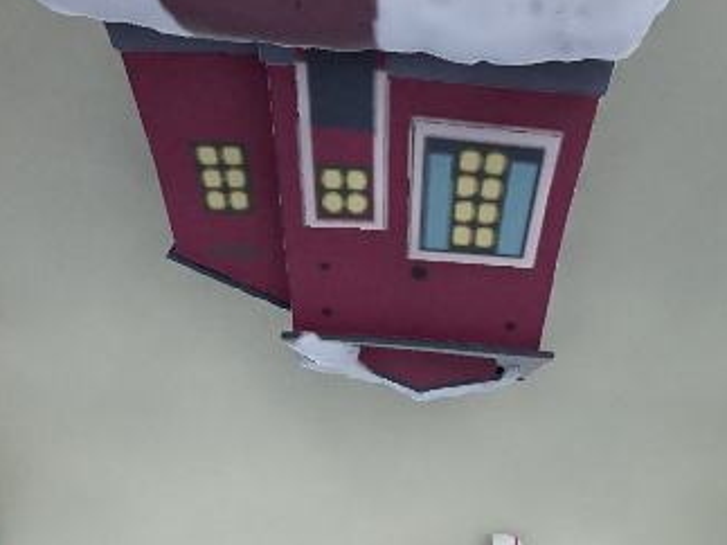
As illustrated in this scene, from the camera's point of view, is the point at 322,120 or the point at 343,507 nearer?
the point at 322,120

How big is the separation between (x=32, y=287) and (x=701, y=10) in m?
0.204

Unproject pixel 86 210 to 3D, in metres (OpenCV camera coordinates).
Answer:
(-0.078, -0.017, 0.195)

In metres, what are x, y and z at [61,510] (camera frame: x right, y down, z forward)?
(-0.130, 0.104, 0.285)

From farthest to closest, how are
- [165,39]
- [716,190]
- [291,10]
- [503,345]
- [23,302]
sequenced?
[23,302], [716,190], [503,345], [165,39], [291,10]

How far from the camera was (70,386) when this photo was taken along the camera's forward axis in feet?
0.782

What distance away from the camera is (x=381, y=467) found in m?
0.251

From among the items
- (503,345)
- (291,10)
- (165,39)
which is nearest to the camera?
(291,10)

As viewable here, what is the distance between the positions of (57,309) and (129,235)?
0.042m

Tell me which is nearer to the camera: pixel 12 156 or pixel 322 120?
pixel 322 120

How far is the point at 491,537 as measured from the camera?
27.3 centimetres

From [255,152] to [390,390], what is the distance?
0.124 meters

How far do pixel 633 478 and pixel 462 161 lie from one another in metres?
0.190

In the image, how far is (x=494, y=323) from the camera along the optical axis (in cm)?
13.5

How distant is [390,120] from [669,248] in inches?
4.38

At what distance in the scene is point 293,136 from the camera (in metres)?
0.115

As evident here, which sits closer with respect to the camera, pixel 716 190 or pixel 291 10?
pixel 291 10

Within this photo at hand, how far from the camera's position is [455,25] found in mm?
85

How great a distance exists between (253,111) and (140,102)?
1.9 cm

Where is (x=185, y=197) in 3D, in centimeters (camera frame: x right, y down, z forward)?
(-3.4, -1.4, 13.2)

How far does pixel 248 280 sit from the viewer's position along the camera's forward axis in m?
0.143

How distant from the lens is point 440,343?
0.449ft

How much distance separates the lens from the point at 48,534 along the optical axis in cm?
29.8
